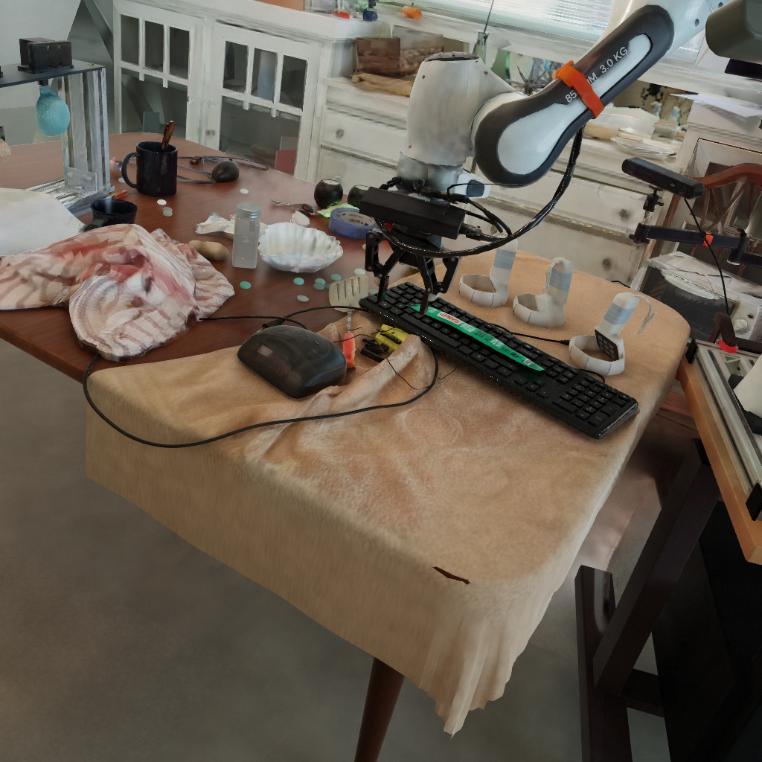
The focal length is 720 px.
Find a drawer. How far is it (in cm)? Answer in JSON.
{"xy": [388, 139], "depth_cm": 279.1}
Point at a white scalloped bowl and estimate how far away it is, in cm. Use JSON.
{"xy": [277, 249], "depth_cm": 138.2}
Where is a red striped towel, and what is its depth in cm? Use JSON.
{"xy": [110, 299], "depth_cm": 102.9}
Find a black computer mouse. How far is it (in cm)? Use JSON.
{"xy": [230, 166], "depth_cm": 174.1}
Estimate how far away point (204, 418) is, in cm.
87.3
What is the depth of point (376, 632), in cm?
80.4
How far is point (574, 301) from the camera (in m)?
1.423
